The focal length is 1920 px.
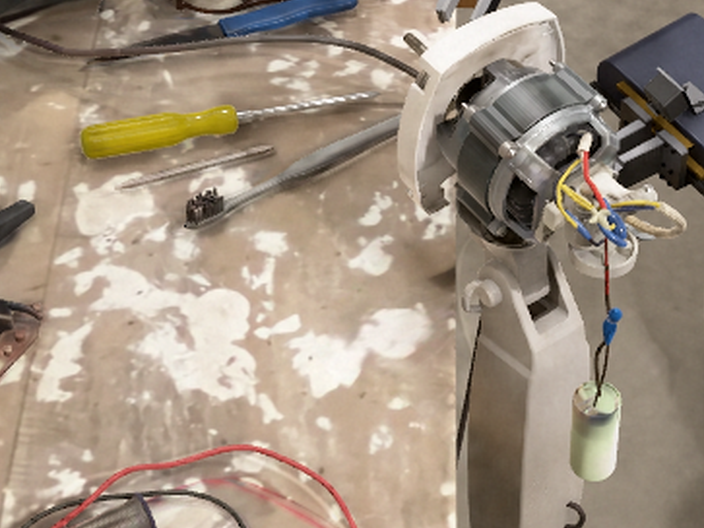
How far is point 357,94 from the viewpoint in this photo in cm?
140.5

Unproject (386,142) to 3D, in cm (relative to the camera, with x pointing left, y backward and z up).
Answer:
(-2.5, -139.4, 8.8)

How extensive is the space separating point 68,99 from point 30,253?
0.505ft

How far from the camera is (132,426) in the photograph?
1219 millimetres

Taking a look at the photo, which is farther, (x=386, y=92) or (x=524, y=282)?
(x=386, y=92)

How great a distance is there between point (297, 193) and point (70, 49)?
0.681 feet

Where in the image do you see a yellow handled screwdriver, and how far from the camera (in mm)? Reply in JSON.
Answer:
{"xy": [119, 136], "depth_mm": 1364}

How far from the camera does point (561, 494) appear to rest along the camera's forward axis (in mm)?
1405

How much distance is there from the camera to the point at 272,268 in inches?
51.57

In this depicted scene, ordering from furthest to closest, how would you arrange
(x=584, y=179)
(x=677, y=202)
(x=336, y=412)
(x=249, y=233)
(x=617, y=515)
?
(x=677, y=202), (x=617, y=515), (x=249, y=233), (x=336, y=412), (x=584, y=179)

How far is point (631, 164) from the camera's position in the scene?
52.17 inches

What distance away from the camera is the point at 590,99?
1182 mm

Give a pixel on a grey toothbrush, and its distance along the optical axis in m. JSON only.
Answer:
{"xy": [346, 150], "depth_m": 1.375}

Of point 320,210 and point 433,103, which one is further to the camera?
point 320,210

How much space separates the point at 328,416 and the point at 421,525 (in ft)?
0.332

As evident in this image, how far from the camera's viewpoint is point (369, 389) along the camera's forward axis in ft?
4.070

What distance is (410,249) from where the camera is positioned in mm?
1323

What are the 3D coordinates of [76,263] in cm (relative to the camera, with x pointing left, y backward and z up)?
(18.8, -131.2, 0.1)

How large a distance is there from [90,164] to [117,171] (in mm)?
21
